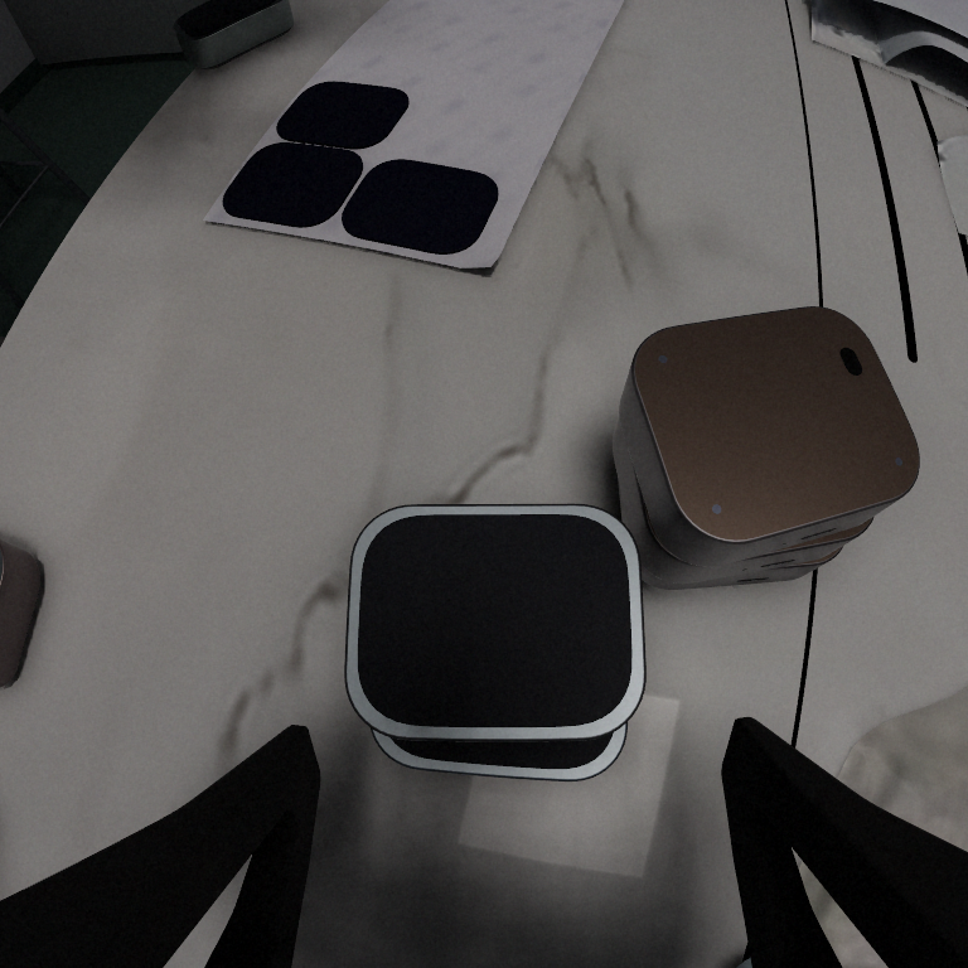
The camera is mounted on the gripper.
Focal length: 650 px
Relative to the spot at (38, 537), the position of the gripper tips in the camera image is lower.
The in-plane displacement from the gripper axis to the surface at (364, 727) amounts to 4 cm left and 3 cm down.
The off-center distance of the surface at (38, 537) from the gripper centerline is 16 cm left.
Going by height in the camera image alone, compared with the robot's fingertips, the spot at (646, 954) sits lower.
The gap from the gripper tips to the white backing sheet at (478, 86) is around 25 cm.
